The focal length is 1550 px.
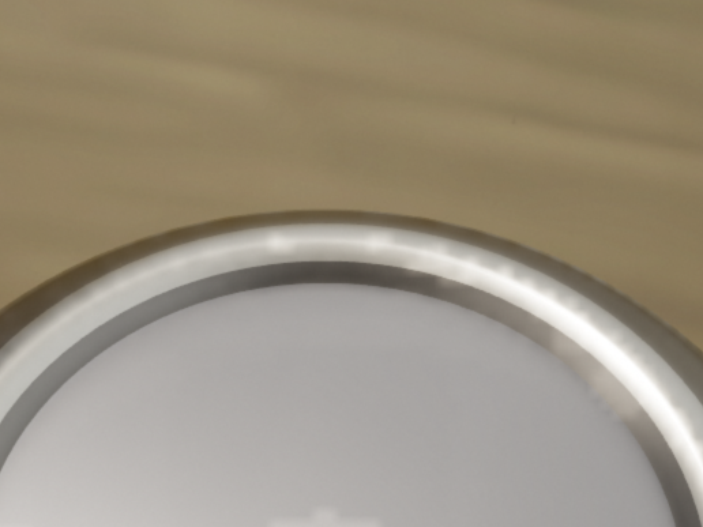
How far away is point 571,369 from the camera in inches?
3.87

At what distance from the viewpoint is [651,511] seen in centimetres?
9.1

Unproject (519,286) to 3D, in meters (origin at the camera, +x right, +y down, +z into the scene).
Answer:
(0.011, 0.001, 0.101)

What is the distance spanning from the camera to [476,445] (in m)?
0.094

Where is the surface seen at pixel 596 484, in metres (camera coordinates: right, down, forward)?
(0.014, 0.013, 0.092)

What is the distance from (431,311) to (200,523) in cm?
2.2

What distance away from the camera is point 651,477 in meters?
0.093

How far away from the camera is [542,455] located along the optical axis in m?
0.094

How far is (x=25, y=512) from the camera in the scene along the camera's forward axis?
9.0cm

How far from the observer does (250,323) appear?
3.94 inches

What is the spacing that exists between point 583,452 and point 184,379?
2.5 cm

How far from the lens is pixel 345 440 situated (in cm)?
9.4

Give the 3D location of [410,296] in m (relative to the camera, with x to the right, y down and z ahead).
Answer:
(0.004, 0.002, 0.102)

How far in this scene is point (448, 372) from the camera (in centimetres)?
9.8

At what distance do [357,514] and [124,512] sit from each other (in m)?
0.014
